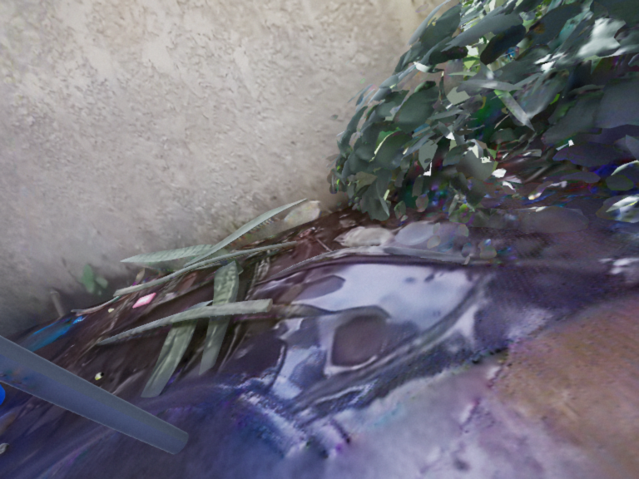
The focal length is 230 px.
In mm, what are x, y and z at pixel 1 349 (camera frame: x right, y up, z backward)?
(-232, -80, -164)

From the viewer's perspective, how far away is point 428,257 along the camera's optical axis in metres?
0.396

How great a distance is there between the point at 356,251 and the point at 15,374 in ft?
1.530

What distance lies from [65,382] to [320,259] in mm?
420

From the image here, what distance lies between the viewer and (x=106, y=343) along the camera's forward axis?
0.551 meters

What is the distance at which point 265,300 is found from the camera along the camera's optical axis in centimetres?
40.3

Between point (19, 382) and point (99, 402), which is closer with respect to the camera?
point (19, 382)

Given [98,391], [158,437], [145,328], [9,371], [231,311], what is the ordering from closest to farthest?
1. [9,371]
2. [98,391]
3. [158,437]
4. [231,311]
5. [145,328]

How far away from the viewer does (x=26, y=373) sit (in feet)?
0.566

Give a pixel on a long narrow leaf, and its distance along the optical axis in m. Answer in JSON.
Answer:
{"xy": [238, 305], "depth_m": 0.409}

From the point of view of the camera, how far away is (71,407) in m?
0.194

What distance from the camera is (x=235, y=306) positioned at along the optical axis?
0.409 metres

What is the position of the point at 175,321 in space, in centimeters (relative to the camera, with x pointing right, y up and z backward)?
(-27.8, -15.9, -43.8)

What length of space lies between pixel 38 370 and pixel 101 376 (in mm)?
410

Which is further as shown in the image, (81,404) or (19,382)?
(81,404)

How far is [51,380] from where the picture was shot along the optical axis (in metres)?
0.183

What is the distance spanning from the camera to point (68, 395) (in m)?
0.191
